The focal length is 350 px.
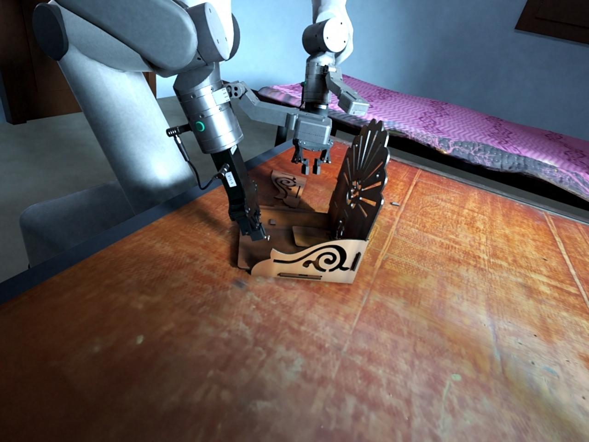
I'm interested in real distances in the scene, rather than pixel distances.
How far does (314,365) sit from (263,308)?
0.10m

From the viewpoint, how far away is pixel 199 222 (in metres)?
0.59

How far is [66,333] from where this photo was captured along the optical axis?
372 millimetres

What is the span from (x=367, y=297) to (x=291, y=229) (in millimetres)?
178

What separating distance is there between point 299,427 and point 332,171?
66.3 cm

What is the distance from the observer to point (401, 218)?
75.4 centimetres

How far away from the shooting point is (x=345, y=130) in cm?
128.5

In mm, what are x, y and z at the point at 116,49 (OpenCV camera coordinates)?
(-359, -347, 699)

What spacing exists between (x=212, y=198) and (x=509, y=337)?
0.54 m

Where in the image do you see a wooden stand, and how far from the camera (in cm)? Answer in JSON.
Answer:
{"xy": [283, 263], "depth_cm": 49.8}

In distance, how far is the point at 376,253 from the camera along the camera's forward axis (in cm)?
61.9

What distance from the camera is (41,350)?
13.79 inches

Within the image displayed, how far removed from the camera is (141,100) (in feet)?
2.66

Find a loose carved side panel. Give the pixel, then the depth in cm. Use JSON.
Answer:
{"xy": [291, 202], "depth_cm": 71.1}

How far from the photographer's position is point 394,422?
35.8 centimetres

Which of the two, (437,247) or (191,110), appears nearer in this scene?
(191,110)

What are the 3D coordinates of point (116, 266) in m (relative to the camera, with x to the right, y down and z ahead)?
(-0.241, 0.061, 0.469)

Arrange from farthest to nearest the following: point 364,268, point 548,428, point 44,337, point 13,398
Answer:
point 364,268
point 548,428
point 44,337
point 13,398

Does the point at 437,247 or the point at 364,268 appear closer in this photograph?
the point at 364,268
